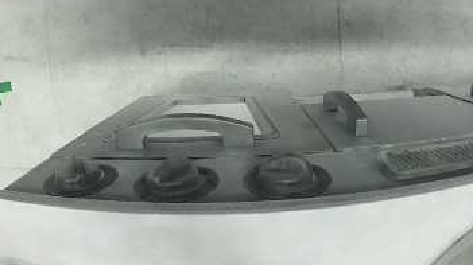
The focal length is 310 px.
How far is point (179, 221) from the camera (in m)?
0.16
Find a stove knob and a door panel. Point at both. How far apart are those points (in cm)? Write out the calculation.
Stove knob: at (173, 174), depth ≈ 19.6 cm
Door panel: at (252, 119), depth ≈ 38.4 cm
Offset across the image ≈ 5.9 cm
Depth offset = 38.4 − 19.6 = 18.8 cm
Distance = √(offset across the image² + depth offset²) = √(5.9² + 18.8²) = 19.7 cm
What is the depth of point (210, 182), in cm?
20.0
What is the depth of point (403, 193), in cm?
16.0
